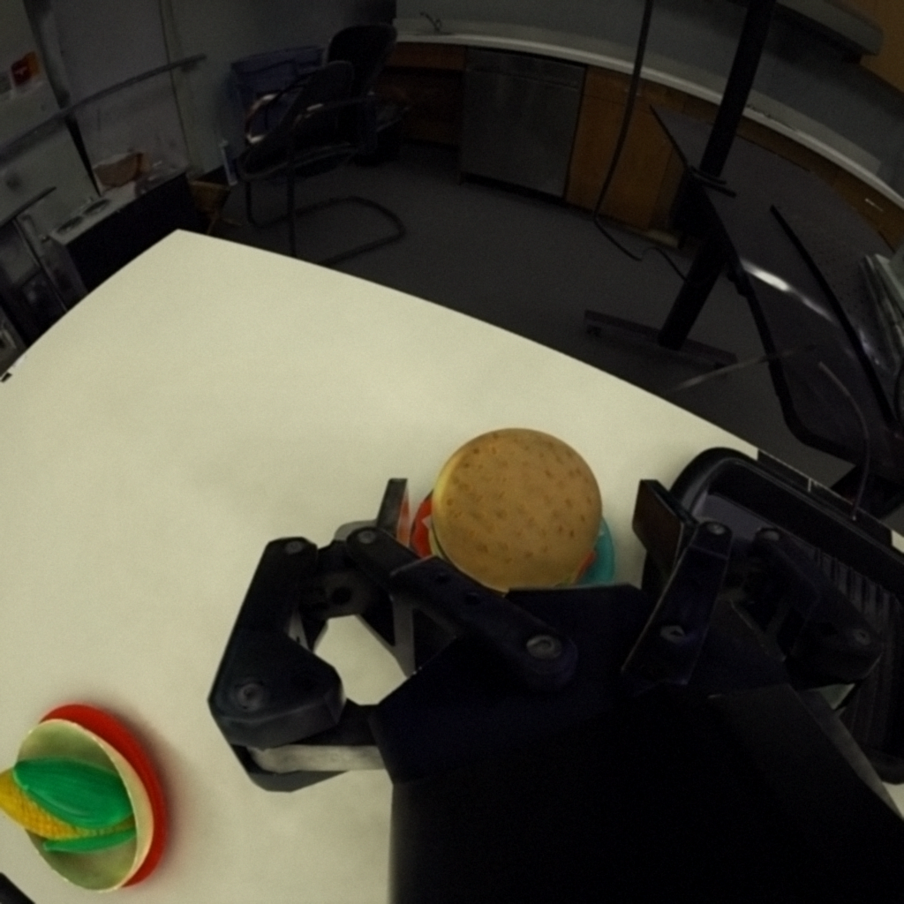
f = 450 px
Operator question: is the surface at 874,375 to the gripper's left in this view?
no

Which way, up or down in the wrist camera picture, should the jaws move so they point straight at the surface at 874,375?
up

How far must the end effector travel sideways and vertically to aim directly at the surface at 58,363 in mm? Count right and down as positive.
(-375, -46)

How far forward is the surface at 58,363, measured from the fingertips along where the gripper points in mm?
146

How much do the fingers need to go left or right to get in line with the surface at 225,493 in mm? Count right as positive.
-152

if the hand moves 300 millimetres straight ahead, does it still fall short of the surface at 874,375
no

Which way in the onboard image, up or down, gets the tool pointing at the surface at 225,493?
down

